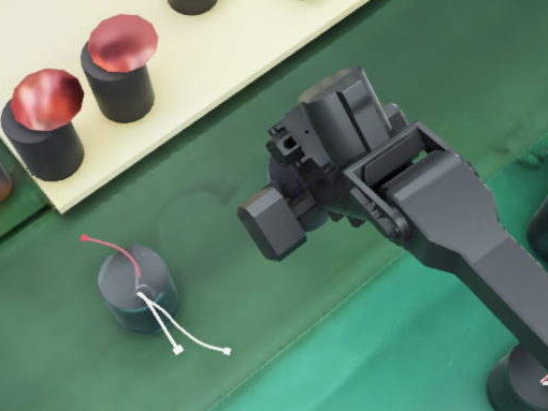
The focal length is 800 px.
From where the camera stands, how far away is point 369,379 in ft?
2.937

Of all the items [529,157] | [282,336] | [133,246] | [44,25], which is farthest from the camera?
[44,25]

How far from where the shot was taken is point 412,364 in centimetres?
90.1

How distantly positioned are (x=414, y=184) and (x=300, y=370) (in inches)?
15.24

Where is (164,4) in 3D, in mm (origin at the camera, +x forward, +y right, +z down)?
(1095, -148, -274)

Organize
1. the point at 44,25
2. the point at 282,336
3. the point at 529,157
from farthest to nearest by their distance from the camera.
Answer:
1. the point at 44,25
2. the point at 529,157
3. the point at 282,336

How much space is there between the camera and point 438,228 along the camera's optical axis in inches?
22.23

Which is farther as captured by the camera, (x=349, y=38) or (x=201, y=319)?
(x=349, y=38)

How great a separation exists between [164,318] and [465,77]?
0.516 meters

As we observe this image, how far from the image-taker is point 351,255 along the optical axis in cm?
97.8

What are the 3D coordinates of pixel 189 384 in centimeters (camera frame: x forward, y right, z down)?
(91.6, -9.7, 20.7)

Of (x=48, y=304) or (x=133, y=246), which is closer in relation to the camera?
(x=133, y=246)

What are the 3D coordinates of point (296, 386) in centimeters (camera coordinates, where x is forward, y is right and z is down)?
(89.3, 2.5, 20.4)

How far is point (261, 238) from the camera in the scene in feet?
2.377

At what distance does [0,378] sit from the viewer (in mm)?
923

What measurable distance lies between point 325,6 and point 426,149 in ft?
1.674

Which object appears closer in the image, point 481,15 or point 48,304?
point 48,304

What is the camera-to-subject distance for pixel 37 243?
0.993 meters

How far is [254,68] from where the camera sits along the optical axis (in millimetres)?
1051

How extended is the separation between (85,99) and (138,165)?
10.9 cm

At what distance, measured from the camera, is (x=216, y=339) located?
0.938m

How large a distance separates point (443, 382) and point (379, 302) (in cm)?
11.6

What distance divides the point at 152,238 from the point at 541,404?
1.608ft
